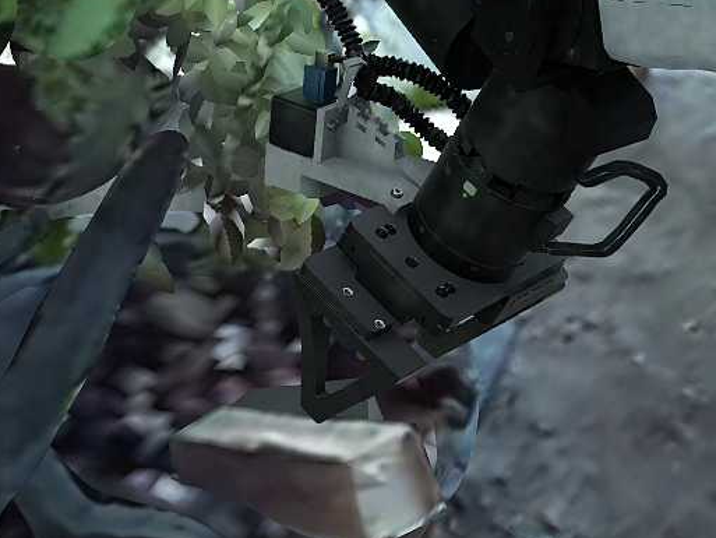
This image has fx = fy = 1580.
Query: Is the small wooden block at pixel <314, 484> more than 990 millimetres from where the picture was taken?
Result: No.
Query: I'm checking: the point at <151, 348> further than 400 millimetres from the camera?
Result: Yes.
Query: What is the distance between the camera and the point at <525, 171>, in mm?
Result: 653 millimetres.
Query: If I drew a straight line from the point at <480, 178> to the small wooden block at pixel <314, 484>, how long would it be, in mm?
Result: 197 millimetres.
Query: What's the depth to the point at <342, 59>, in mm?
Result: 723 millimetres.
Query: Estimate how far from the lens the point at <567, 91> is. (in mm)
Result: 628 millimetres.
